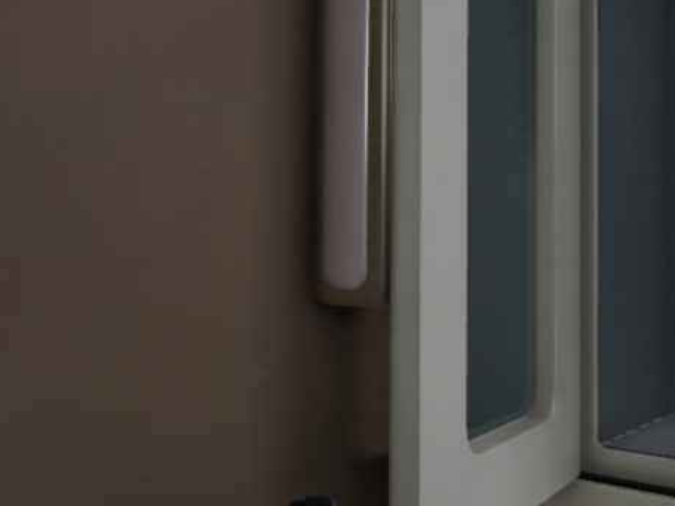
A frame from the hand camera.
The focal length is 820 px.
Which is nearer in depth, point 579,478 or point 309,382?

point 309,382

Which is nearer in depth, point 159,248 or point 353,296?

point 159,248

Which is nearer in depth, point 411,98 or point 92,123?

point 92,123

Is point 457,55 at less than 20 centimetres from the camera? Yes or no?

no

What distance is there between point 353,296 and point 579,478?

19.0 centimetres

